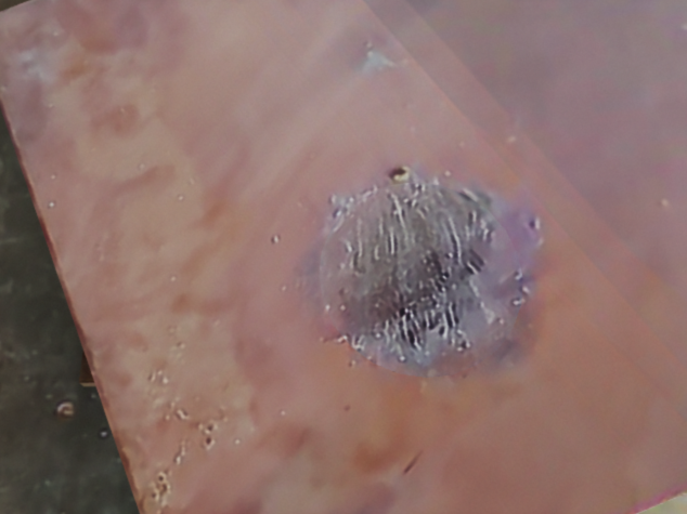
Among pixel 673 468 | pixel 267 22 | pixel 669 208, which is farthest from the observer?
pixel 267 22

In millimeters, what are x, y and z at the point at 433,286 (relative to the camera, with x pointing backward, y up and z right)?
(-581, -14, 43)

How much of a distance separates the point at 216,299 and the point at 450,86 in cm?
15.8

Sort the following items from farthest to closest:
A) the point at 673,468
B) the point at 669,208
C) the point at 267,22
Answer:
1. the point at 267,22
2. the point at 669,208
3. the point at 673,468

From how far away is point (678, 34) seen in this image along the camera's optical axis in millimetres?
614

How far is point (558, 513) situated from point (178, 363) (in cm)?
18.8

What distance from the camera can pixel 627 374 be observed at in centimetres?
56.5

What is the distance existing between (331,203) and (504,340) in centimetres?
10.7

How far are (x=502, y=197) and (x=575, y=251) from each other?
44mm

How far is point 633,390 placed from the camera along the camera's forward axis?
1.848 ft

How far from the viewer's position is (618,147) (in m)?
0.598

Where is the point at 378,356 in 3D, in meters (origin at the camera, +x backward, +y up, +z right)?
(-0.575, -0.047, 0.016)

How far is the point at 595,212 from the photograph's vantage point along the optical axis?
58.9 cm

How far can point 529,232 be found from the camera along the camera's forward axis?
0.589 meters

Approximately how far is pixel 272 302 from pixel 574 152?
16.4 centimetres

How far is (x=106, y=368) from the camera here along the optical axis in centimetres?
58.1

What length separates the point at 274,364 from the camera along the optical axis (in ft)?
1.893

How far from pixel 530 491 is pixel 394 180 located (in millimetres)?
162

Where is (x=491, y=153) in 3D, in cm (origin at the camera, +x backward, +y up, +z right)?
(-60.2, 5.1, 7.2)

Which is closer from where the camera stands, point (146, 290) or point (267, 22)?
point (146, 290)

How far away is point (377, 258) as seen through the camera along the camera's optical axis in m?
0.587

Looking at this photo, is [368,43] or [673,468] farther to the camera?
[368,43]
